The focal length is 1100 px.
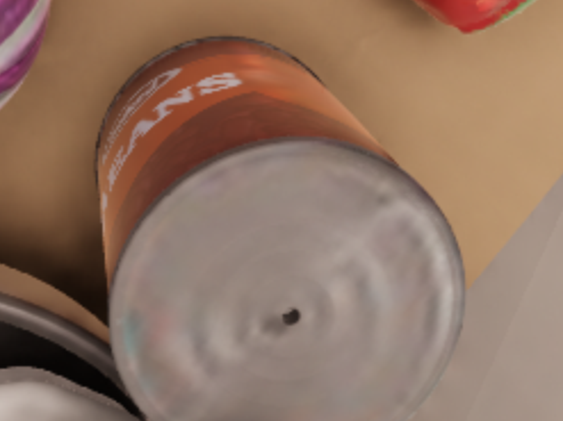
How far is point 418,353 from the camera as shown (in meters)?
0.137

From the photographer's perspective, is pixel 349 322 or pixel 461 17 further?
pixel 461 17

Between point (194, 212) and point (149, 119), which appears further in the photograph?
point (149, 119)

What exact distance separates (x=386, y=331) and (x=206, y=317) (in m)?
0.022

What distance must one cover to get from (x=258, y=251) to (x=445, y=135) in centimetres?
7.6

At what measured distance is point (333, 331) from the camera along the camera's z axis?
0.133 metres

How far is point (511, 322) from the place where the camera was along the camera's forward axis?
0.192 meters

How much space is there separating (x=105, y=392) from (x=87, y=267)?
2.4 cm

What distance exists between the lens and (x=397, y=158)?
0.636 feet

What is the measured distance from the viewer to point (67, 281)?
191 mm

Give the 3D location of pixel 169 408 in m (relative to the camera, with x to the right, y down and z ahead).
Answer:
(-0.014, 0.024, 0.133)

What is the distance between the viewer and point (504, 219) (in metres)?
0.202

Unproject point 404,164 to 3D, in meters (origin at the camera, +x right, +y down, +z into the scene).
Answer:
(0.022, -0.008, 0.195)

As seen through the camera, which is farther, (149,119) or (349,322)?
(149,119)

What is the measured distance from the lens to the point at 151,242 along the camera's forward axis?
0.125 m

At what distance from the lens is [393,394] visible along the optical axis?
0.138 meters

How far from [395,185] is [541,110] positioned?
77 millimetres

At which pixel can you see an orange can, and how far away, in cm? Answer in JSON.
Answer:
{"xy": [276, 310], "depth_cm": 13.1}
